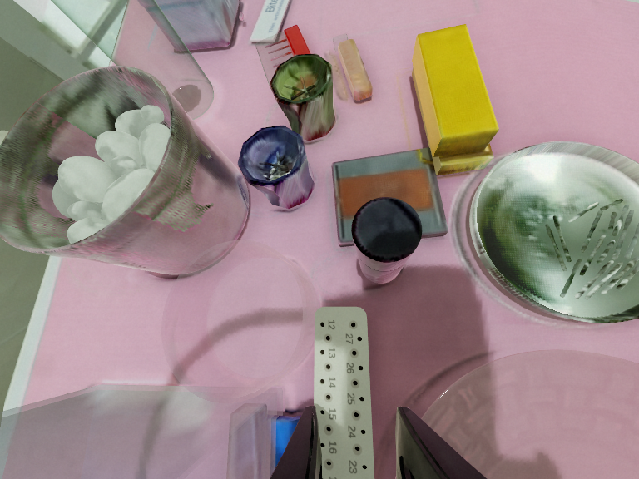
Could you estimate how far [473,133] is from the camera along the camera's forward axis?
102 mm

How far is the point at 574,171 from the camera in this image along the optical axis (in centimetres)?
11.2

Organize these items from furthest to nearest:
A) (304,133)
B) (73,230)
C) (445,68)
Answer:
(304,133), (445,68), (73,230)

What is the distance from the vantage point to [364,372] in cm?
8.3

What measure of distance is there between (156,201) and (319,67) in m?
0.10

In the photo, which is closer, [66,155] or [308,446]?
[308,446]

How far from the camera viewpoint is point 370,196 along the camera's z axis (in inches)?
4.71

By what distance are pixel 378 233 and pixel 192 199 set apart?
0.07 metres

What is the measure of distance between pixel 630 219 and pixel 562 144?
0.04 meters

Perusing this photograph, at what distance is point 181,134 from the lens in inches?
3.40

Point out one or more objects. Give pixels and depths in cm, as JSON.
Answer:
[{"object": "clear short cylinder", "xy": [211, 345], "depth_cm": 11.8}, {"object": "round metal dish", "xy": [586, 180], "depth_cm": 11.0}, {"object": "yellow box", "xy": [461, 111], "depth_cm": 10.5}, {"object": "small black bottle", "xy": [379, 223], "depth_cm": 6.8}]

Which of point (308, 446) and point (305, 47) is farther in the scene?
point (305, 47)

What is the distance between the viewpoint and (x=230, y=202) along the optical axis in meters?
0.12

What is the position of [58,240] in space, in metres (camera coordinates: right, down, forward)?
(-0.104, 0.001, 0.100)

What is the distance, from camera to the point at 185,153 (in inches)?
3.44

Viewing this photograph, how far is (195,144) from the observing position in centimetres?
9.5

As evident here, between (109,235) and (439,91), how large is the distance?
138 mm

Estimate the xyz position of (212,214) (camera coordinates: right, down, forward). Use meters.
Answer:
(-0.046, -0.011, 0.108)
